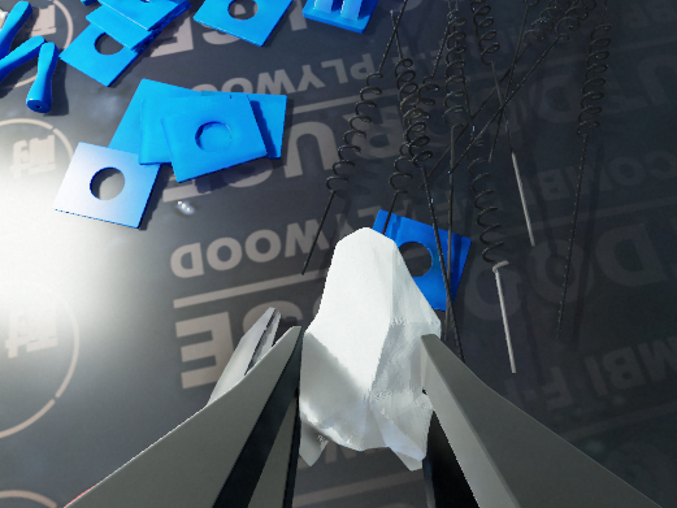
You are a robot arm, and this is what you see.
Compared with the fingertips, the metal spring at <606, 26> sits off to the side by 11.9 centimeters to the right.
Ignoring sideways offset, the metal spring at <606, 26> is ahead of the fingertips along the approach axis by 15.7 centimeters.
Comparing the blue plate at <244, 117> with the blue flat plate at <100, 72>, the fingertips are nearer to the blue plate.
